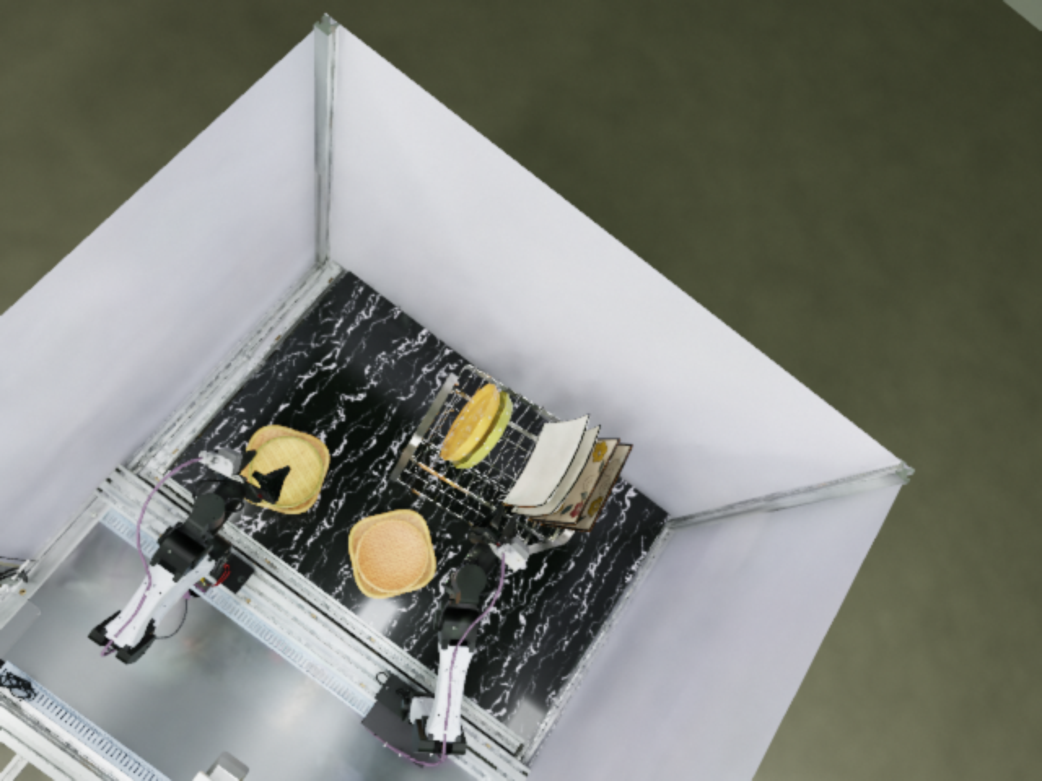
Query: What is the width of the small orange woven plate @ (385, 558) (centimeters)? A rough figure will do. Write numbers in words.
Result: eighteen centimetres
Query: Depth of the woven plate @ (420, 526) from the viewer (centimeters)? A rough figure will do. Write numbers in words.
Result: two hundred eight centimetres
